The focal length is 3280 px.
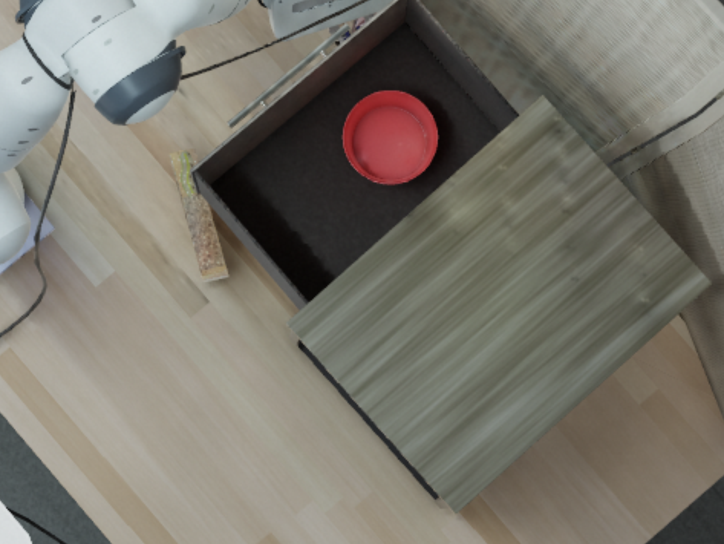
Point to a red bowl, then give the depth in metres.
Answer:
[403,123], 4.078 metres

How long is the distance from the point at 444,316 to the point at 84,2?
0.56m

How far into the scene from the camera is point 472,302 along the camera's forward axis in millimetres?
3846

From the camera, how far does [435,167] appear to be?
13.372ft

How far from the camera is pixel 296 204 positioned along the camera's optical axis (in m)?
4.07

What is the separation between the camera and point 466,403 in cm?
383.6

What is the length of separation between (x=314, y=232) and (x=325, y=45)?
0.24m

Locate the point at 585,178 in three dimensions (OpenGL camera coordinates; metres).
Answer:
(0.264, 0.110, -3.862)

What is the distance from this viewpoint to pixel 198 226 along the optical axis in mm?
4188

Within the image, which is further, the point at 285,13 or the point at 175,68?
the point at 285,13

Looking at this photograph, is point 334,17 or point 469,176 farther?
point 334,17

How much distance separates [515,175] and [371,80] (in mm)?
311

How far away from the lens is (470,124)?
160.72 inches

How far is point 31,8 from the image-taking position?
12.173 feet

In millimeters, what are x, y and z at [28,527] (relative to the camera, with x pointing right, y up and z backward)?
(-514, -393, -5043)

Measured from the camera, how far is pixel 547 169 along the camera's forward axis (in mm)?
3861

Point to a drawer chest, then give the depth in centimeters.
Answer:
(498, 285), 384.8 centimeters

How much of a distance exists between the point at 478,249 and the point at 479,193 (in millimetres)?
65

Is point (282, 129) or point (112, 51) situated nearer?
point (112, 51)
